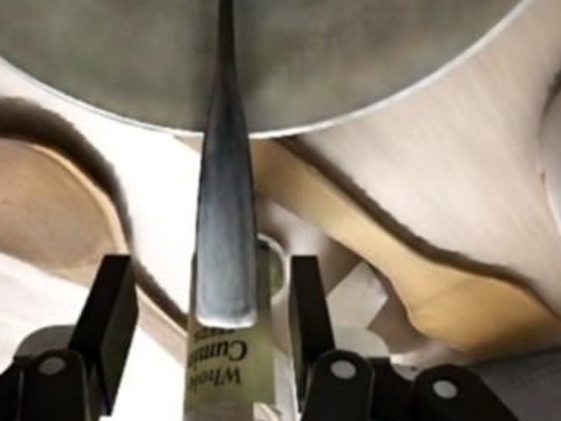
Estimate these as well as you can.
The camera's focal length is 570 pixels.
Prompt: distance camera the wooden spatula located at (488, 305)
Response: 31.3cm

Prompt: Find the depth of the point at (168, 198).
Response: 24.6cm

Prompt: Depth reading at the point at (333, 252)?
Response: 28.1cm

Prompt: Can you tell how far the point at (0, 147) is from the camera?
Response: 20.7cm

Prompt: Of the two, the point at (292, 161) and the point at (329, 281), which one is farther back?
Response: the point at (329, 281)

